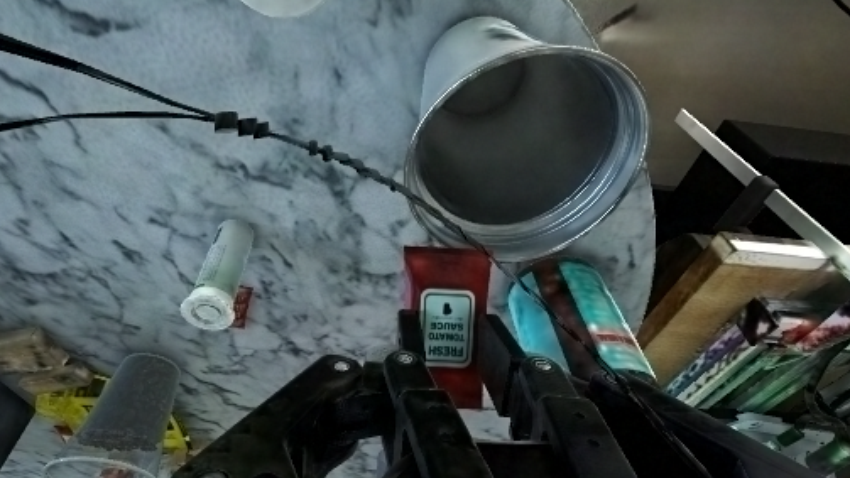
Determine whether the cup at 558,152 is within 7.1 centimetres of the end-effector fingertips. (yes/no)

No

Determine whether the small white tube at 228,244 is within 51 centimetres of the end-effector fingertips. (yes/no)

Yes

